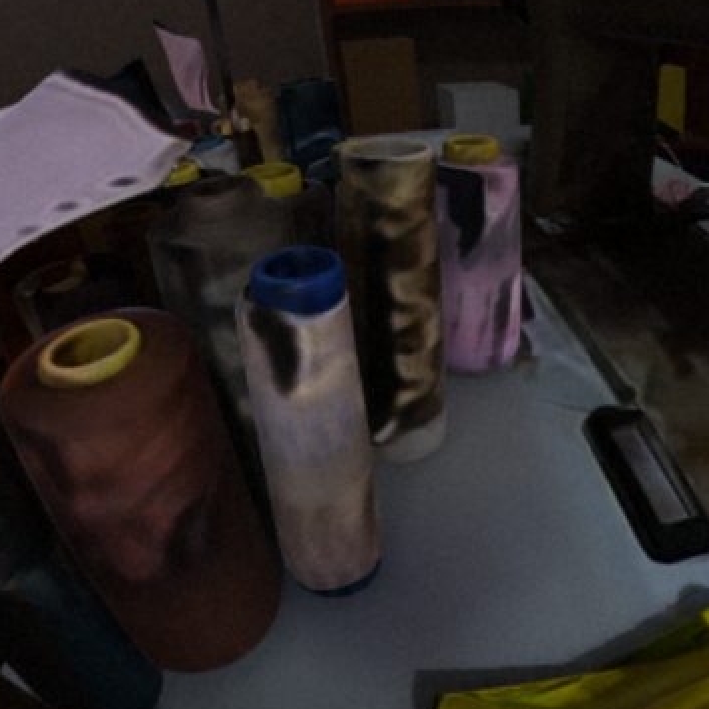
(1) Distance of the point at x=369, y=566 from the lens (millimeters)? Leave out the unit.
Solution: 166
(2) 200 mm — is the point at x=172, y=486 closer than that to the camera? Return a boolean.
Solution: True
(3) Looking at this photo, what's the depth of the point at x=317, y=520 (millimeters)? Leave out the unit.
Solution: 147
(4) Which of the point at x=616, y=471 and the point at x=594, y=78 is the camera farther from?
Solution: point at x=594, y=78
